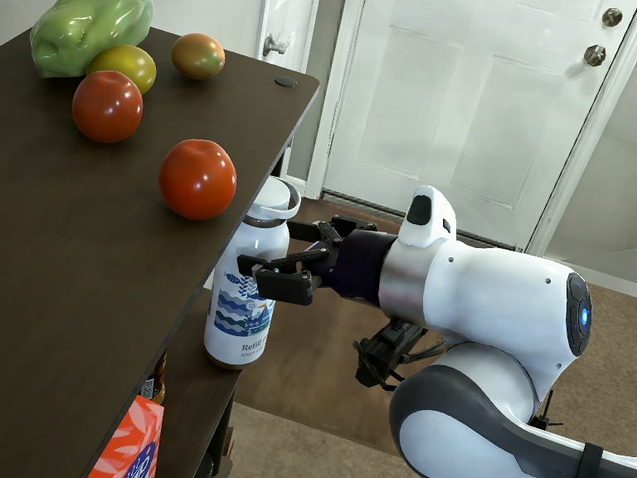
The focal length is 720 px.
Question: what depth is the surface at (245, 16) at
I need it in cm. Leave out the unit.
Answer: 188.3

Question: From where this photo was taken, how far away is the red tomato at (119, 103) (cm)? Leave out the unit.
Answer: 57.5

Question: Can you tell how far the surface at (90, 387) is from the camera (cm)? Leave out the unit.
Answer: 40.8

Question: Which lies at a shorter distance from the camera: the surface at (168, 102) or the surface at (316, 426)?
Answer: surface at (168, 102)

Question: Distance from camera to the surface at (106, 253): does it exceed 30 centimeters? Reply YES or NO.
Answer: YES

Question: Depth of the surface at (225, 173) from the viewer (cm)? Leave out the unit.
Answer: 52.7

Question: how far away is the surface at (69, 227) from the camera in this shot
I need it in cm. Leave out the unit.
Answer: 51.2

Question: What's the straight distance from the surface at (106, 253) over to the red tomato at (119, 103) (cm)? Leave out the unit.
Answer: 14.0

